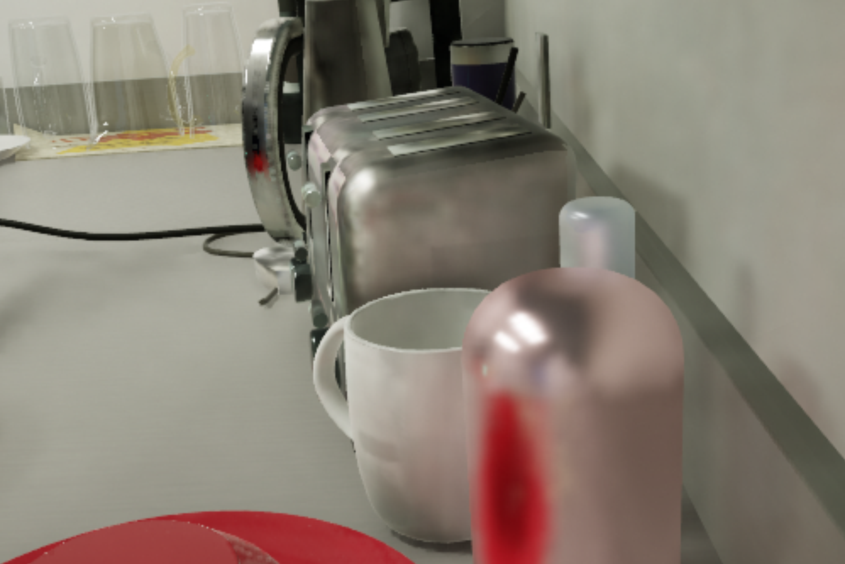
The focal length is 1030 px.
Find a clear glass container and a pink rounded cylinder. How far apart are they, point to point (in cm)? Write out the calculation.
Clear glass container: pixel (200, 26), depth ≈ 171.0 cm
Pink rounded cylinder: pixel (601, 486), depth ≈ 39.5 cm
Difference in the image plane ≈ 68.3 cm
Depth difference = 171.0 - 39.5 = 131.5 cm
Straight-line distance = √(difference in the image plane² + depth difference²) = √(68.3² + 131.5²) = 148.2 cm
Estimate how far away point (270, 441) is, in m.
0.657
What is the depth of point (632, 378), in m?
0.384
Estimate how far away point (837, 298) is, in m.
0.385
